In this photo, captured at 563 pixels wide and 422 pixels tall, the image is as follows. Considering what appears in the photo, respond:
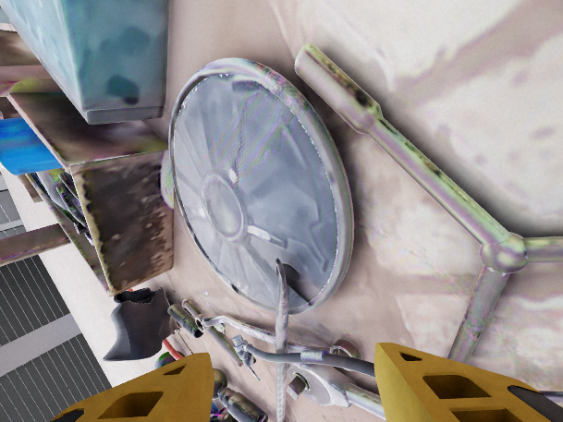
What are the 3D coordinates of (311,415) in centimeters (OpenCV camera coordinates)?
(3.5, 24.1, 29.7)

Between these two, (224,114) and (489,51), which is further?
(224,114)

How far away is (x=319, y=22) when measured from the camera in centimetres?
15.0

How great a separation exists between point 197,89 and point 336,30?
0.355 feet

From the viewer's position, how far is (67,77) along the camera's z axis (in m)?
0.226

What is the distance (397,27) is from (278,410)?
0.381m

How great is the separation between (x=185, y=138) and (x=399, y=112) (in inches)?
6.72

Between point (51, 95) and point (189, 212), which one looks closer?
point (189, 212)

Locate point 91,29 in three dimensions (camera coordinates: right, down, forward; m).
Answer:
(-0.134, -0.128, 0.201)

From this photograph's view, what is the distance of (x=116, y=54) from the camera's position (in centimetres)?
22.2

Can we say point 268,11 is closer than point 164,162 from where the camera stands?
Yes

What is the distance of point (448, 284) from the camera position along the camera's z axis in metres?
0.145

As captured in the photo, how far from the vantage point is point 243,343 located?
1.016 feet

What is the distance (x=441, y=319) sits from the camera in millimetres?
154

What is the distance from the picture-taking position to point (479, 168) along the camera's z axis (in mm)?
121

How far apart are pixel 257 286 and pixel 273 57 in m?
0.176

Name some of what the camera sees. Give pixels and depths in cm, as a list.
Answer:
- grey hubcap [263, 195]: 18.1 cm

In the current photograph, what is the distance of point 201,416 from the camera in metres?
0.073
